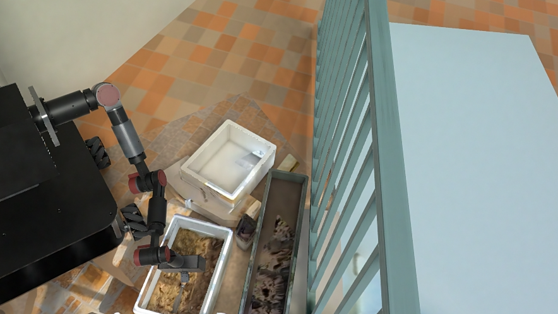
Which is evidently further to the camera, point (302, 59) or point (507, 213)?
point (302, 59)

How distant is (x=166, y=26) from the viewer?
9.002 ft

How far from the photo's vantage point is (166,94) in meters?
2.426

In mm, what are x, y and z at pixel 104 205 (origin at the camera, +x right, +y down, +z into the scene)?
(-634, 176, 1666)

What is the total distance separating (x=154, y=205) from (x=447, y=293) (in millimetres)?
1202

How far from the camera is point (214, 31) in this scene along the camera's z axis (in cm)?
276.1

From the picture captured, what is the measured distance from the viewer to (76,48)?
213.7 cm

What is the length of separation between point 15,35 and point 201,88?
929 millimetres

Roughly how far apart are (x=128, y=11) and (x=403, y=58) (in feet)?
5.074

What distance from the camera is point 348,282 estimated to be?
1849mm

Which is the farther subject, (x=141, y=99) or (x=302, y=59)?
(x=302, y=59)

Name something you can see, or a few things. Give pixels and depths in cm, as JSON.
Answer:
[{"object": "small planter", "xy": [243, 231], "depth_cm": 189.5}]

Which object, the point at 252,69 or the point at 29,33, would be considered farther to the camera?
the point at 252,69

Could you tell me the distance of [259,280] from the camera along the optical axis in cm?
170.5

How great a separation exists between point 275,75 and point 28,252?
1.548m

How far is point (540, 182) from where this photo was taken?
224.6 centimetres

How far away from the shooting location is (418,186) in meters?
2.158

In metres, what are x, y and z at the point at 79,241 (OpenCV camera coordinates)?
(-0.762, 0.323, 1.756)
